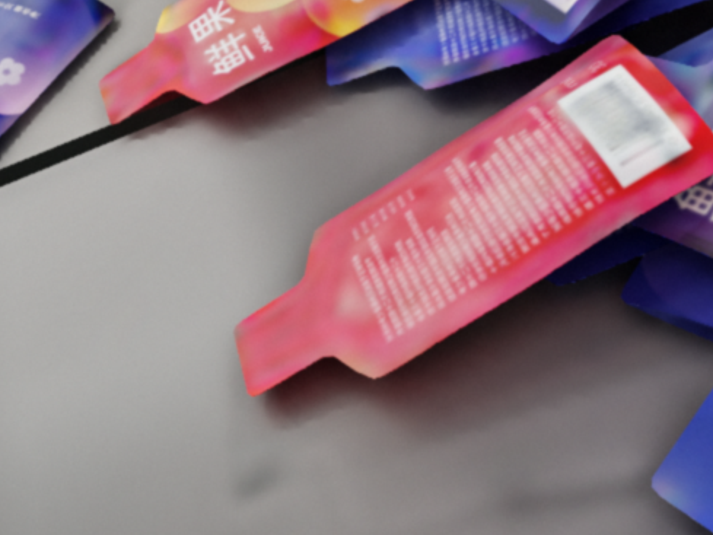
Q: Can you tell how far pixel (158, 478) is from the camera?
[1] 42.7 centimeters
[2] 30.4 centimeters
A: [2] 30.4 centimeters
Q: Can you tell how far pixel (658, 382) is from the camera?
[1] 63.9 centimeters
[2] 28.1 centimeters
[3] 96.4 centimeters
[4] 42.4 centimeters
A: [2] 28.1 centimeters
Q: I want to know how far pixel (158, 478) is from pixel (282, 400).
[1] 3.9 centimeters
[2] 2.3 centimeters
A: [1] 3.9 centimeters
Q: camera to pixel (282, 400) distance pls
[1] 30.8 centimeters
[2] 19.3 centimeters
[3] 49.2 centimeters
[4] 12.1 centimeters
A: [1] 30.8 centimeters
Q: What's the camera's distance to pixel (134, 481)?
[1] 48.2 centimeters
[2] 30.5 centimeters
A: [2] 30.5 centimeters
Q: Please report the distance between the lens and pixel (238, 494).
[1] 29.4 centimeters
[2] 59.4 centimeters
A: [1] 29.4 centimeters
